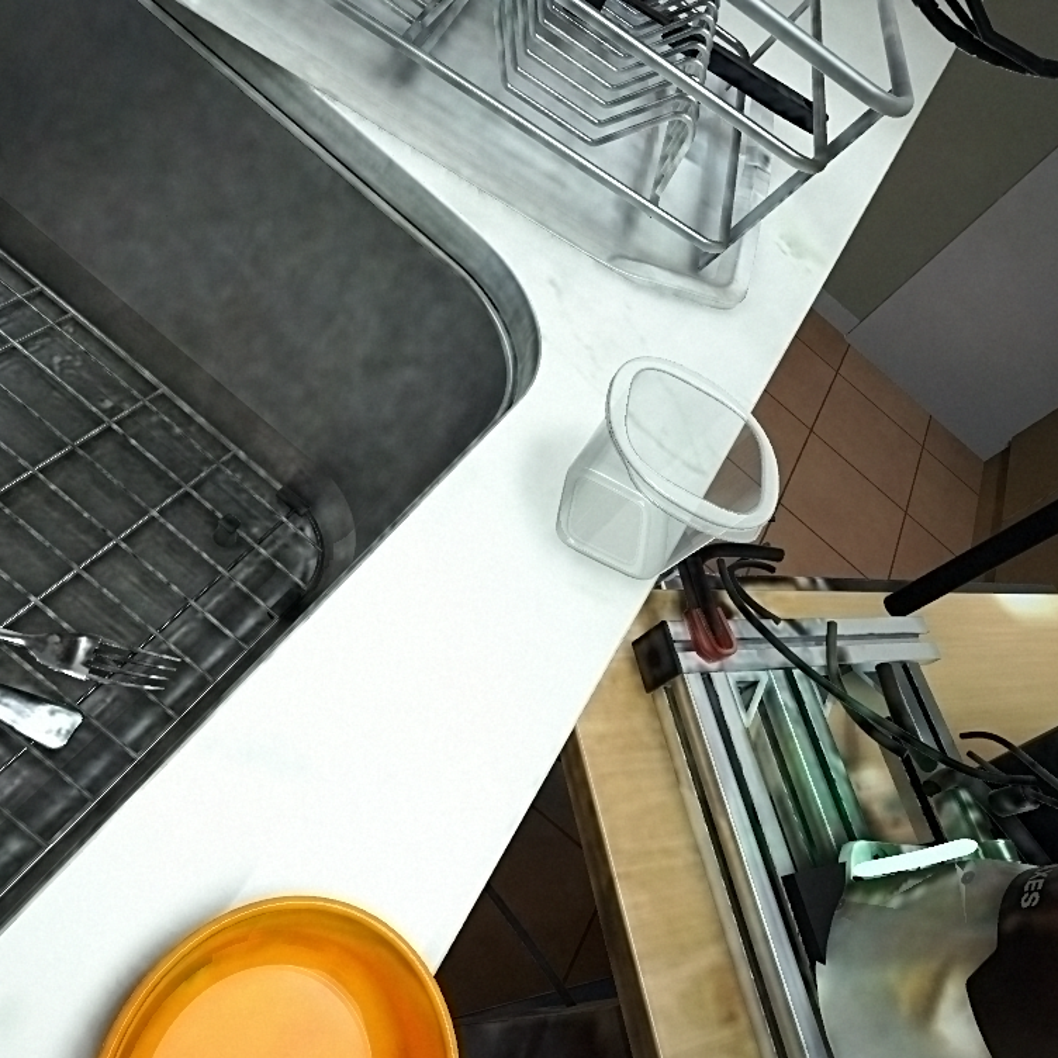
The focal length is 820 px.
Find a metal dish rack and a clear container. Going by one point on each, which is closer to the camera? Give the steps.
Metal dish rack: at (782, 33), depth ≈ 33.4 cm
Clear container: at (628, 514), depth ≈ 28.3 cm
Comparison: 28.3 < 33.4
Closer to the camera: clear container
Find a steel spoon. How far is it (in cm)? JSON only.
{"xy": [24, 719], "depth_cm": 38.8}
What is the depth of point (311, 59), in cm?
38.9
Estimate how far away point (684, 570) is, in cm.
56.7
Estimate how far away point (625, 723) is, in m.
0.536
